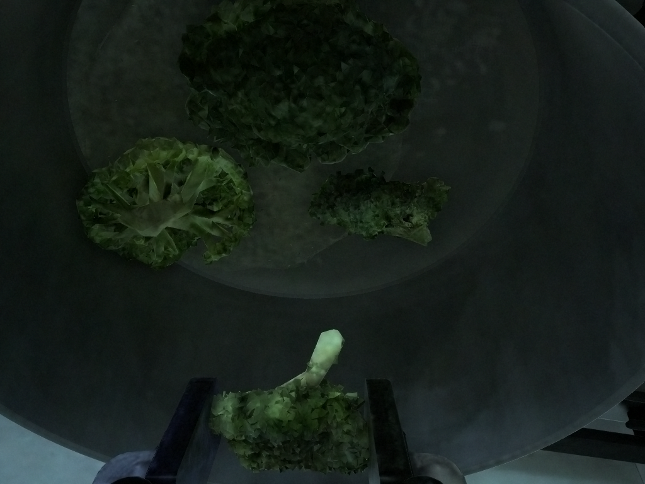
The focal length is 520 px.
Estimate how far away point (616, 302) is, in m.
0.154
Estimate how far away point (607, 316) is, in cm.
15.8
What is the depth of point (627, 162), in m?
0.140
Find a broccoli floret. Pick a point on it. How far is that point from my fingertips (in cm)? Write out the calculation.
Where the fingertips would meet: pixel (291, 399), depth ≈ 15.0 cm
Broccoli floret: pixel (359, 194), depth ≈ 19.7 cm
Ahead = object depth − fingertip depth = 19.7 − 15.0 = 4.7 cm
Right of the fingertips ≈ 2.3 cm
Down from the fingertips ≈ -6.3 cm
Total distance = √(ahead² + right² + down²) = √(4.7² + 2.3² + (-6.3)²) = 8.2 cm
